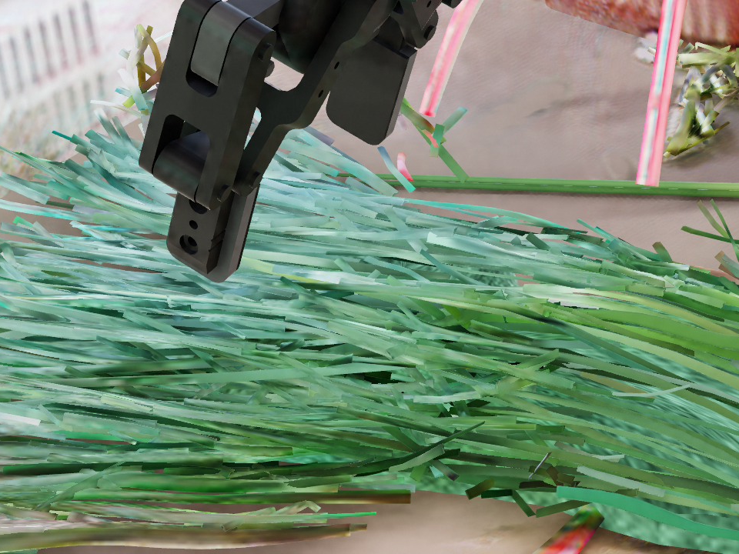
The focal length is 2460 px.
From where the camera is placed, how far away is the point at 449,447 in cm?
89.6

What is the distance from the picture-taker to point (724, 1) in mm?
1137

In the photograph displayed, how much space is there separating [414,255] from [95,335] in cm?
12.6

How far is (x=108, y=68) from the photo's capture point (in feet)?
4.536

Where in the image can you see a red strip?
(570, 532)

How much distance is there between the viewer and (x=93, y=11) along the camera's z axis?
1364 millimetres

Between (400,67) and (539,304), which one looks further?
(539,304)

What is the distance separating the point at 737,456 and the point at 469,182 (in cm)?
26.2

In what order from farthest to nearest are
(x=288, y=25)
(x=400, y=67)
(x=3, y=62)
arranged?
1. (x=3, y=62)
2. (x=400, y=67)
3. (x=288, y=25)

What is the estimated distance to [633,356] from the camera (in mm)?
866

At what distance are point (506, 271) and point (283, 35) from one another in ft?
0.900

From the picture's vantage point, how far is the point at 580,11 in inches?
47.14

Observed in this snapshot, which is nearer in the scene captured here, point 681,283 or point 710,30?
point 681,283

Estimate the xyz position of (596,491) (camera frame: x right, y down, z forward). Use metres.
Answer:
(0.078, 0.074, 0.847)

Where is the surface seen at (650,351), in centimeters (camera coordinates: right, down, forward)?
(9.9, 2.6, 86.3)

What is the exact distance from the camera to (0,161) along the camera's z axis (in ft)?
4.405

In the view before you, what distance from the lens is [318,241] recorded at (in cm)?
98.8

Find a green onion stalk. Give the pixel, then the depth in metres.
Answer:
(706,187), 1.056 metres

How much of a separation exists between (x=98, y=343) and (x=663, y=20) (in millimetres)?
259
